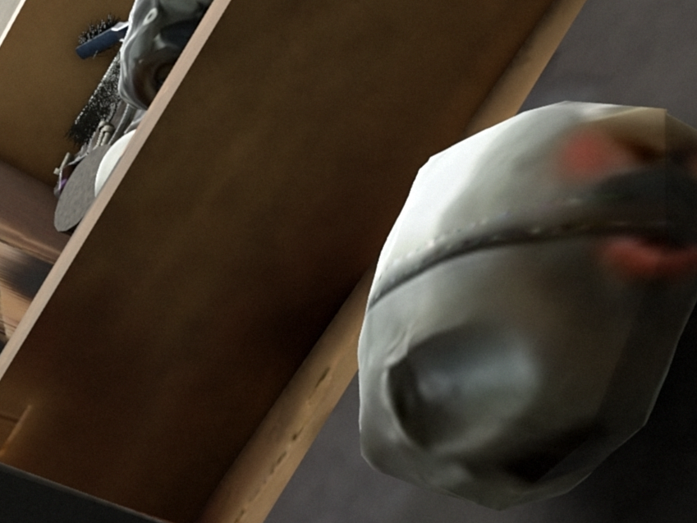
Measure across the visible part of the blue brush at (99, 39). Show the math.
Actual span ≈ 3.6 cm
Endpoints: (86, 58), (115, 20)
Apparent span = √((115 - 86)² + (58 - 20)²) = 48 px
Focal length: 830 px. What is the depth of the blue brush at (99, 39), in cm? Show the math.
Distance = focal length × actual span / apparent span = 830 × 3.6 / 48 = 62.2 cm
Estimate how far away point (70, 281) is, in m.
0.28
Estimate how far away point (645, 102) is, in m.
0.22
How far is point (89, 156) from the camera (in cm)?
46.1
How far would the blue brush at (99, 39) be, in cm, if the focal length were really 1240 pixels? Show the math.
Distance = focal length × actual span / apparent span = 1240 × 3.6 / 48 = 93.0 cm
